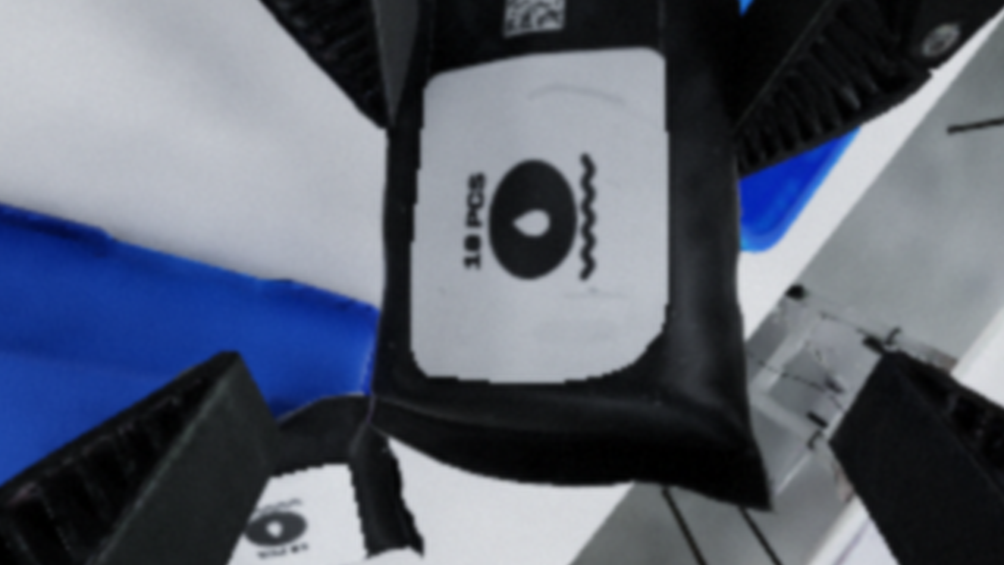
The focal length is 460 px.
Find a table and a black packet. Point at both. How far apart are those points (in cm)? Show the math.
Table: at (1002, 365), depth ≈ 80.2 cm
Black packet: at (603, 356), depth ≈ 8.6 cm
Difference in the image plane ≈ 82.6 cm
Depth difference = 80.2 - 8.6 = 71.6 cm
Total distance = √(difference in the image plane² + depth difference²) = √(82.6² + 71.6²) = 109.3 cm
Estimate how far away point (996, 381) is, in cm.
81.0
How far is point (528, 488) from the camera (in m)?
0.401
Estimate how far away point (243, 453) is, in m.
0.075
